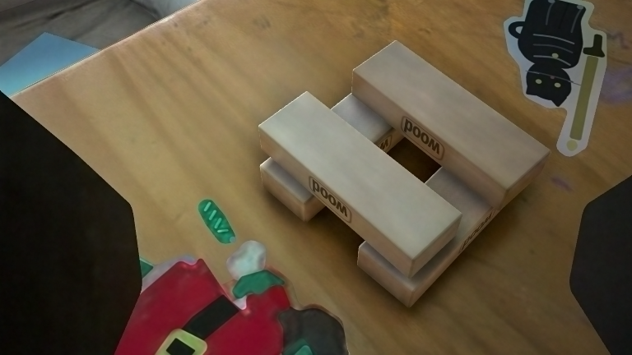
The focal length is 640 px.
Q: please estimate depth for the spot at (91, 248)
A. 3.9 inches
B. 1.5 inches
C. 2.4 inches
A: C
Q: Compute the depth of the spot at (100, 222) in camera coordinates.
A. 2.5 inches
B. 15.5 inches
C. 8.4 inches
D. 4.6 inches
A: A
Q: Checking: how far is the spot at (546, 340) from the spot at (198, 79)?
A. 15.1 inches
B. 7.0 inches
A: B
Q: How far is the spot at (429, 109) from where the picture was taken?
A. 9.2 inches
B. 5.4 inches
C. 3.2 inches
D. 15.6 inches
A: A
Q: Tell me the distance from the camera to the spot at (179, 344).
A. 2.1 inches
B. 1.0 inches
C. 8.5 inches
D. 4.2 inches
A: C
